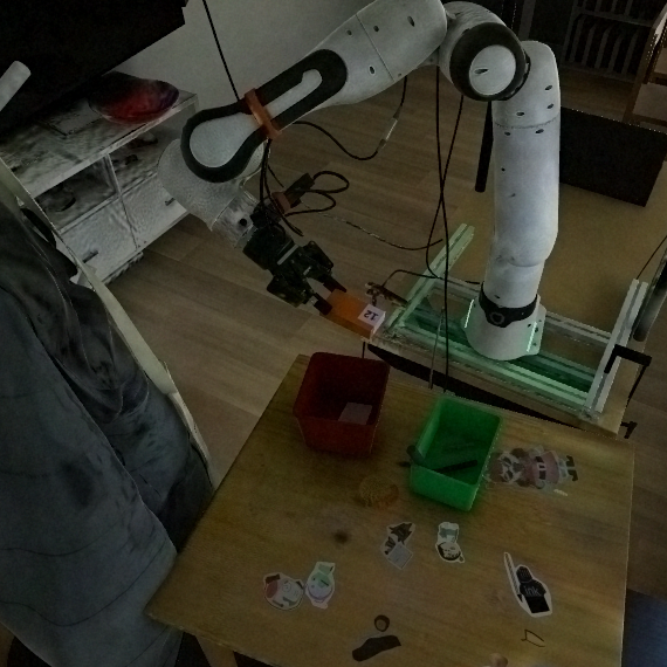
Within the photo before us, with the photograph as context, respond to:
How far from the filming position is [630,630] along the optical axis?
127.2cm

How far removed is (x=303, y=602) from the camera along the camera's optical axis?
2.721ft

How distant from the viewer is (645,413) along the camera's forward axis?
2.19 meters

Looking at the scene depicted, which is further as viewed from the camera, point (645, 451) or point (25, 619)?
point (645, 451)

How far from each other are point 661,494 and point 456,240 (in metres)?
1.10

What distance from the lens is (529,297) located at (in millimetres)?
1239

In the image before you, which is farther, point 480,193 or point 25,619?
point 480,193

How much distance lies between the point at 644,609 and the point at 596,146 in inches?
48.02

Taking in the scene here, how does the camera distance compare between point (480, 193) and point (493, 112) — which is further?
point (480, 193)

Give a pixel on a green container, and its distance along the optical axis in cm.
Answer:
(453, 421), 100.0 cm

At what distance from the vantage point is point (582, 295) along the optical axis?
155.8cm

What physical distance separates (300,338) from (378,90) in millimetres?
1623

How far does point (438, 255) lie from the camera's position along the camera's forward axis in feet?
5.30

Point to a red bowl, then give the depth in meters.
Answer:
(135,101), 2.612 meters

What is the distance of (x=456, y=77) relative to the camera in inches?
34.90

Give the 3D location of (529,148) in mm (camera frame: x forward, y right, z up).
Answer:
(1007, 320, 303)

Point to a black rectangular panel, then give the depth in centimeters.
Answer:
(591, 138), 174.0 centimeters

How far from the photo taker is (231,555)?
88.1 centimetres

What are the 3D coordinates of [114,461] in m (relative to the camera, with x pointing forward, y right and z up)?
(0.756, -0.257, -0.151)

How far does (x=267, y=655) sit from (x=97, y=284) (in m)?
0.51

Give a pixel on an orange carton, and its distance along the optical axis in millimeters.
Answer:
(365, 323), 1014 millimeters

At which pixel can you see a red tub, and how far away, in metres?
(338, 378), 1.047 metres
